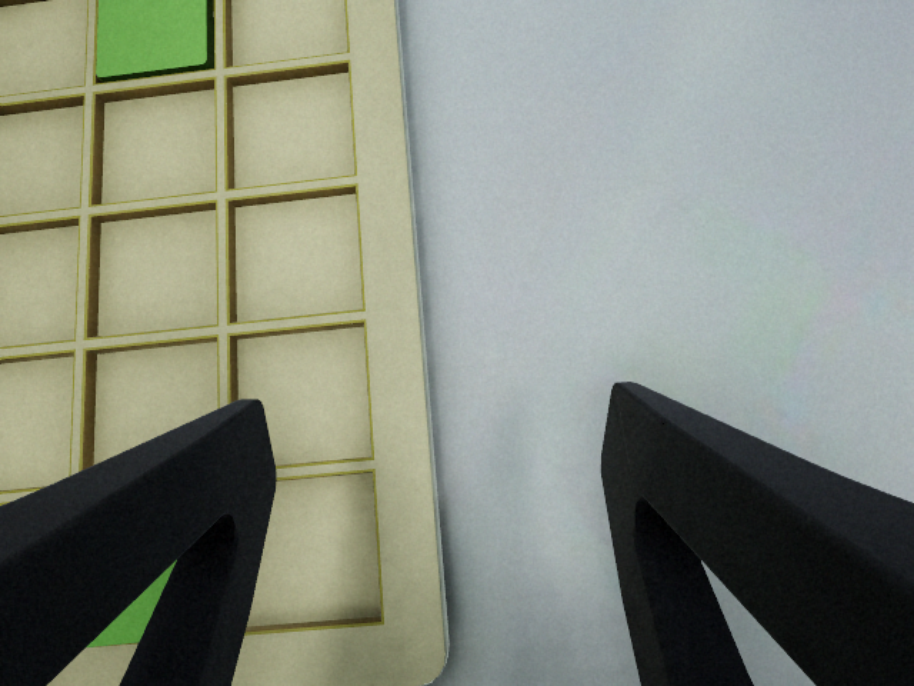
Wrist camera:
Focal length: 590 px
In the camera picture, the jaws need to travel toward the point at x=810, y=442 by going down.
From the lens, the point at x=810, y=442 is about 4 inches away.
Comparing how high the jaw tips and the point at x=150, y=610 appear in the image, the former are higher.
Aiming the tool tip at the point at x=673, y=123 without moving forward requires 2 inches right and 1 inch up.
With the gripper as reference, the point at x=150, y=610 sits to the left.
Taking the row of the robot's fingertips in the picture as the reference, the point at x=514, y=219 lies above it.
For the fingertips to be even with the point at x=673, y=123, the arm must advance 3 inches.
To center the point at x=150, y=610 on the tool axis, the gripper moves 2 inches left and 2 inches down.
